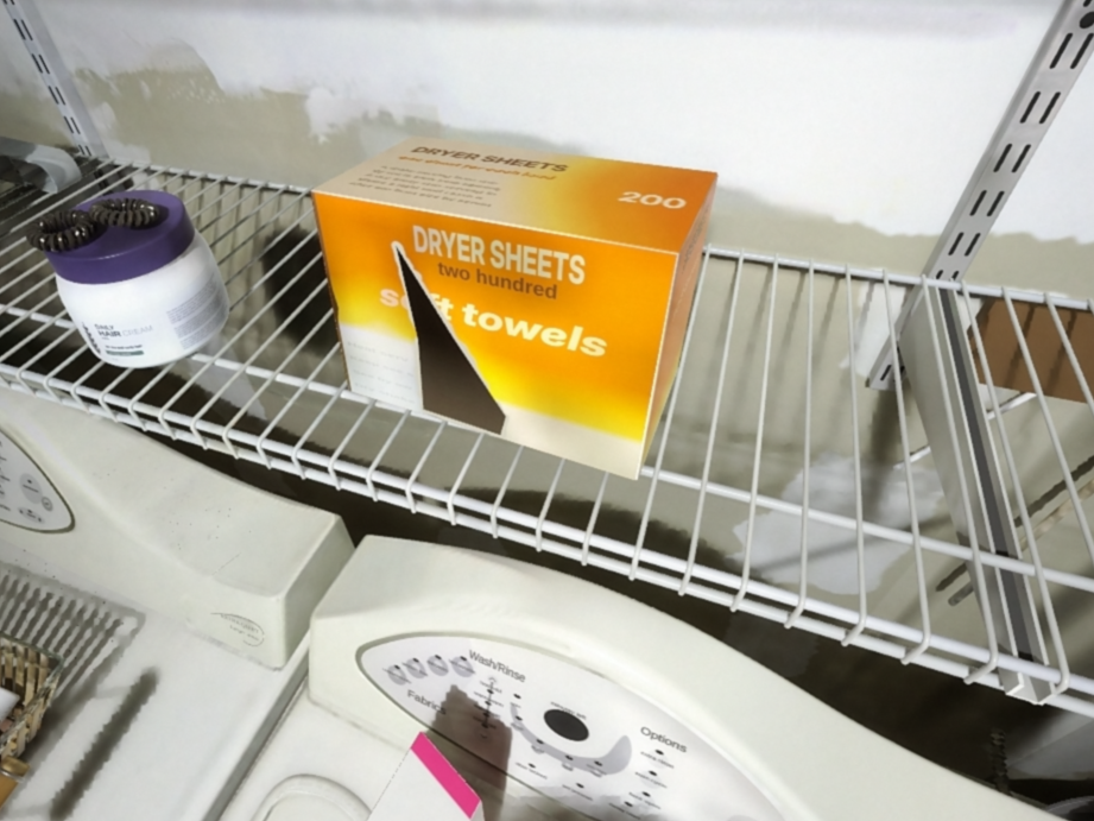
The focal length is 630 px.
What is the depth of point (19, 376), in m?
0.439
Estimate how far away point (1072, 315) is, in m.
0.462
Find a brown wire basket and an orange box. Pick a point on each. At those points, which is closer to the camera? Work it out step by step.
Brown wire basket: at (6, 778), depth ≈ 41.1 cm
Orange box: at (473, 309), depth ≈ 30.2 cm
Depths: 30.2 < 41.1
Closer to the camera: orange box
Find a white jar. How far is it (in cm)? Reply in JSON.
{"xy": [197, 294], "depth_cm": 42.0}
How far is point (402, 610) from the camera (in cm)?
49.4
